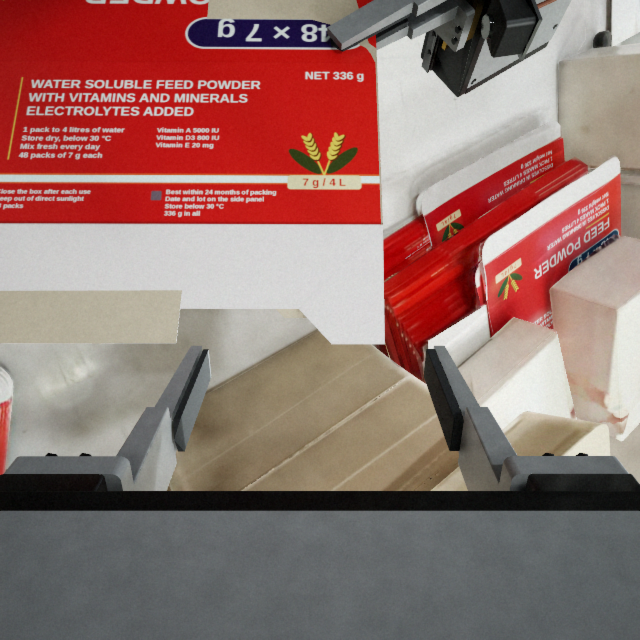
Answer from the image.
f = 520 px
the point at (330, 21) L-R distance from jaws: 0.007m right
Aim at the point at (214, 237) image vertical direction: Up
measured fingertip distance to the point at (159, 26): 0.211m
the point at (214, 237) L/R of the fingertips: Left
